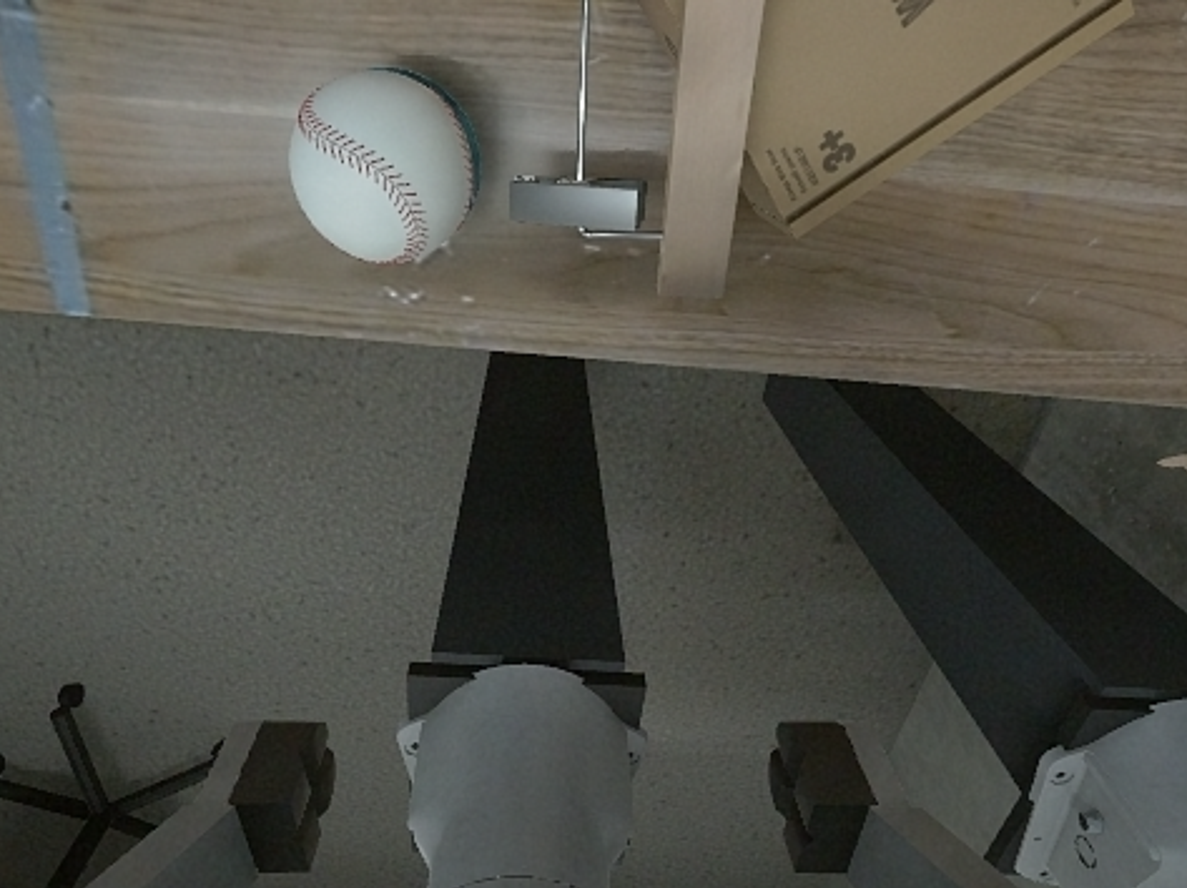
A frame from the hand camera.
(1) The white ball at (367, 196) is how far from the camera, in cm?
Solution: Maybe 25.9 cm.
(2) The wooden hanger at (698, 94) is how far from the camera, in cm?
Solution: Maybe 26.5 cm.
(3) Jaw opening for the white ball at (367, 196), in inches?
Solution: About 2.7 in across.
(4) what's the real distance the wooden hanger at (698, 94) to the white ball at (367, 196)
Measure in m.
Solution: It's about 0.130 m.
